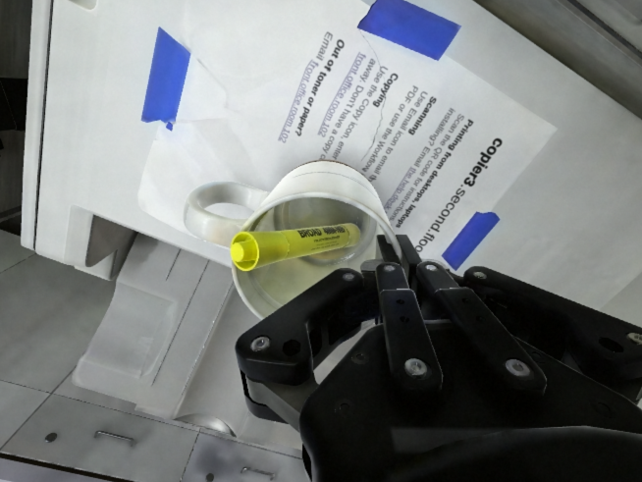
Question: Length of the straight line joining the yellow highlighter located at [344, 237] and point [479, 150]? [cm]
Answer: About 13.5 centimetres, straight-line.

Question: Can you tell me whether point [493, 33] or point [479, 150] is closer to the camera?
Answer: Going with point [493, 33].

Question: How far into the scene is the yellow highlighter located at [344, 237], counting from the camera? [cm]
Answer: Estimated at 20.5 centimetres.

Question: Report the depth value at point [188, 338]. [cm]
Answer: 37.6 centimetres, roughly.

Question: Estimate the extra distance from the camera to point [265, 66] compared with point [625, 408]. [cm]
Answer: It's 14.0 centimetres deeper.

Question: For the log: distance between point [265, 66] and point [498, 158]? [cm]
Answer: Around 19.6 centimetres.

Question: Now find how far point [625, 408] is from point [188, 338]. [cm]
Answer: About 39.9 centimetres.

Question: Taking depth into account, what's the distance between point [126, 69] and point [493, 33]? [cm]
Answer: Somewhere around 26.2 centimetres.

